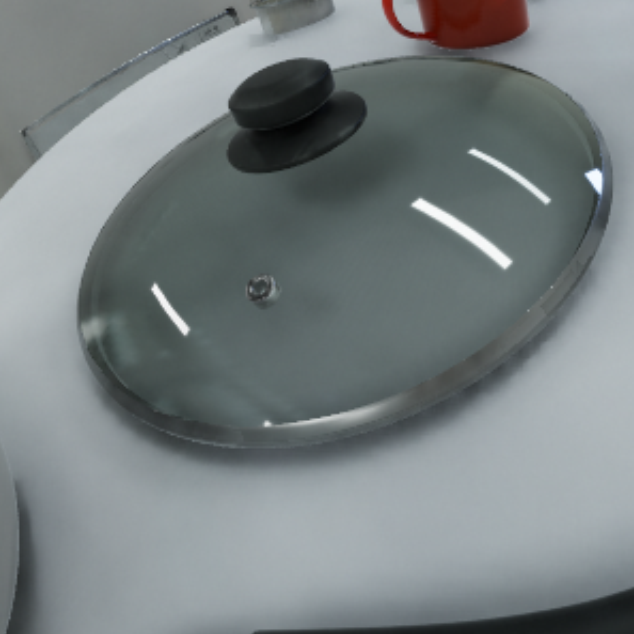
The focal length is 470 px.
1. please estimate depth for pixel (603, 165)
~5.4 in
2. please estimate depth for the small low steel pot @ (282, 7)
~16.3 in
3. please estimate depth for pixel (438, 496)
~4.2 in
4. please estimate depth for pixel (24, 129)
~50.9 in
5. please estimate depth for pixel (176, 440)
~5.7 in
